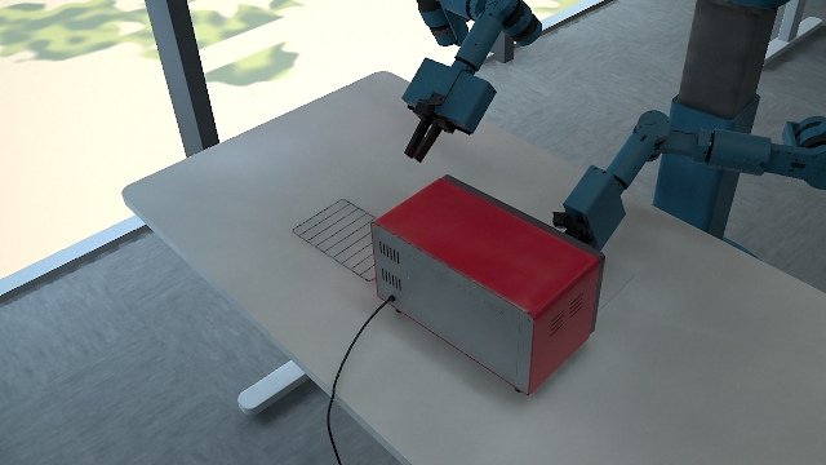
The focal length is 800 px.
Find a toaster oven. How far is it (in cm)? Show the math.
Location: (473, 280)
Edges: (389, 209), (587, 340)
Size in pixels = sqrt((587 - 389)^2 + (340 - 209)^2) = 237 px
Actual size: about 38.1 cm
Distance = focal length * actual size / size in pixels = 800 * 38.1 / 237 = 128.6 cm
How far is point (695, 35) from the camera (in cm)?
159.1
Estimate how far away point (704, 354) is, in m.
1.31
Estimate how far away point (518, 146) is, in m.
1.81
